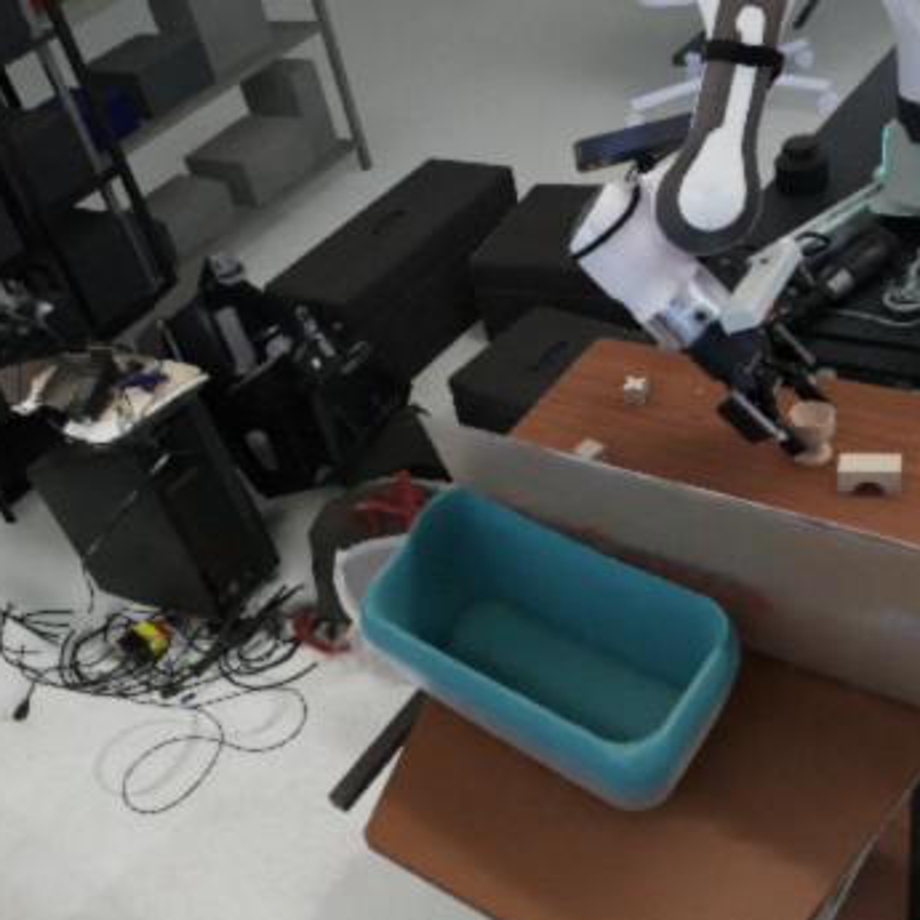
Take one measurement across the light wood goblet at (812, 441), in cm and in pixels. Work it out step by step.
Actual span ≈ 7.0 cm
Edge pixels: (812, 403), (812, 466)
Apparent span = 466 - 403 = 63 px
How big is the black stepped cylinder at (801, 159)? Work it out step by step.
Actual span ≈ 9.5 cm
Edge pixels: (801, 133), (801, 196)
Apparent span = 196 - 133 = 63 px
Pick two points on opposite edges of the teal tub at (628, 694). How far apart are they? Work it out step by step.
Actual span ≈ 22.4 cm
Edge pixels: (493, 735), (600, 555)
Apparent span = √((600 - 493)² + (735 - 555)²) = 209 px
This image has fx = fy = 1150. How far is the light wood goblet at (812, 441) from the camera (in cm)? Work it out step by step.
Depth = focal length · actual span / apparent span = 1150 · 7.0 / 63 = 127.8 cm
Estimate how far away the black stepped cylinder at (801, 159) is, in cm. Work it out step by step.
Depth = focal length · actual span / apparent span = 1150 · 9.5 / 63 = 173.4 cm
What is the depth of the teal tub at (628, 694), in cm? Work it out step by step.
Depth = focal length · actual span / apparent span = 1150 · 22.4 / 209 = 123.3 cm
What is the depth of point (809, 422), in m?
1.27
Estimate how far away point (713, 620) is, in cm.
113.1
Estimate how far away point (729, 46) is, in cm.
107.2
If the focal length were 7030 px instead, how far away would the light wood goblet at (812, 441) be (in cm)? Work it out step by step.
Depth = focal length · actual span / apparent span = 7030 · 7.0 / 63 = 781.1 cm
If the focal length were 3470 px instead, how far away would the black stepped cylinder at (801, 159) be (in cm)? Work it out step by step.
Depth = focal length · actual span / apparent span = 3470 · 9.5 / 63 = 523.3 cm
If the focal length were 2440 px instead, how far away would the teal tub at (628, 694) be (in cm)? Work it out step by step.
Depth = focal length · actual span / apparent span = 2440 · 22.4 / 209 = 261.5 cm
